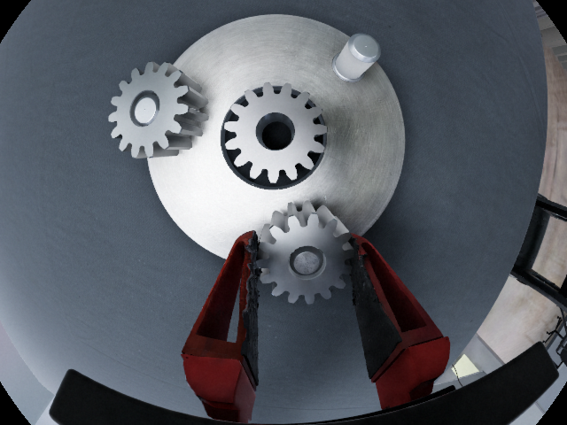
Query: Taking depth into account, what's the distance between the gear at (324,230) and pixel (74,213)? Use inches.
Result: Best guess: 7 inches.
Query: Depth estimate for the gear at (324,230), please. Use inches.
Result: The camera is 3 inches from the gear at (324,230).
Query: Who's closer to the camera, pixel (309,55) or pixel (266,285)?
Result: Closer: pixel (309,55)
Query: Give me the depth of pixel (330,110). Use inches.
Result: 4 inches.
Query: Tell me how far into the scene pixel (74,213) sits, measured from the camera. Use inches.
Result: 5 inches, roughly.
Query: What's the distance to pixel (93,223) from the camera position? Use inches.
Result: About 5 inches.
